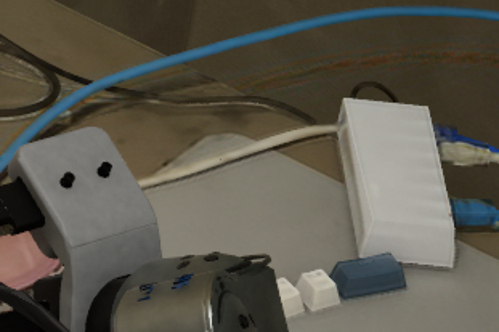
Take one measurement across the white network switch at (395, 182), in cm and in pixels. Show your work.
Physical span ≈ 5.0 cm
Edges: (348, 191), (442, 175)
Span in pixels = √((442 − 348)² + (191 − 175)²) = 95 px
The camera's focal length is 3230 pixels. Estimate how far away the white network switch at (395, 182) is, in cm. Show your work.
Depth = focal length × physical span / span in pixels = 3230 × 5.0 / 95 = 170.0 cm
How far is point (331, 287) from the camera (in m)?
1.626
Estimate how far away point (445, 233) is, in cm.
166.0
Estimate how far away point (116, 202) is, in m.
1.396
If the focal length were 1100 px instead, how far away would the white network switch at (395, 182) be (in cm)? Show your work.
Depth = focal length × physical span / span in pixels = 1100 × 5.0 / 95 = 57.9 cm
